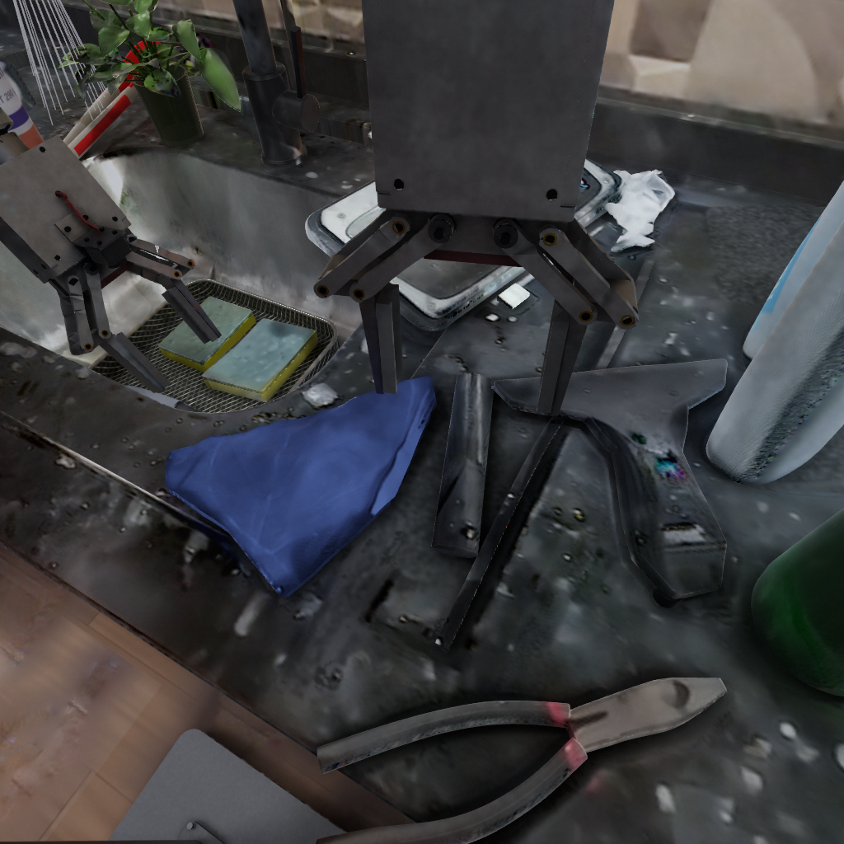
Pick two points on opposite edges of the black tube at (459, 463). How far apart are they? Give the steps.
Real size ≈ 2.7 cm
Opposite edges: (444, 462), (486, 467)
Size in the image = √((486 - 444)² + (467 - 462)²) = 42 px
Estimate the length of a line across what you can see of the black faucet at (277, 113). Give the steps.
Real size ≈ 7.3 cm
Opposite edges: (254, 119), (318, 104)
Size in the image = √((318 - 254)² + (119 - 104)²) = 66 px
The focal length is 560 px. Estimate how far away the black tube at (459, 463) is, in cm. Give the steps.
Distance from the camera = focal length × real size / size in the image = 560 × 2.7 / 42 = 36.0 cm
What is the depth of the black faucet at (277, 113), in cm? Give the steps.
Distance from the camera = focal length × real size / size in the image = 560 × 7.3 / 66 = 61.9 cm
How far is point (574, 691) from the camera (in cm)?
28.6
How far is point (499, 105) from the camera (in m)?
0.198
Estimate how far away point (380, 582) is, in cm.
32.4
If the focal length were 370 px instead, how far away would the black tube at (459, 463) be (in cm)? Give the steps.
Distance from the camera = focal length × real size / size in the image = 370 × 2.7 / 42 = 23.8 cm
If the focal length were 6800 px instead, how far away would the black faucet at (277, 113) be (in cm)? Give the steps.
Distance from the camera = focal length × real size / size in the image = 6800 × 7.3 / 66 = 752.1 cm
